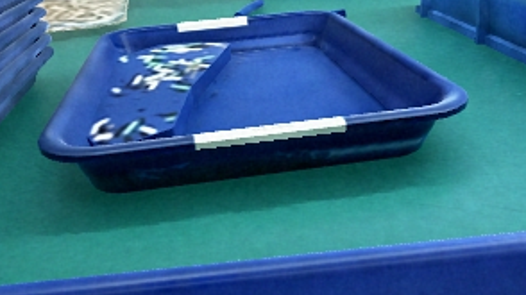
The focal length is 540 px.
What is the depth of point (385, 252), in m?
0.124
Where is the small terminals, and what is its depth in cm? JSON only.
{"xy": [179, 74], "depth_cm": 31.1}
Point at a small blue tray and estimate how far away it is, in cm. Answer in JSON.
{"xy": [380, 97], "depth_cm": 27.3}
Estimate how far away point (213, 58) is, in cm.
34.0
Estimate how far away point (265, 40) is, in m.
0.393
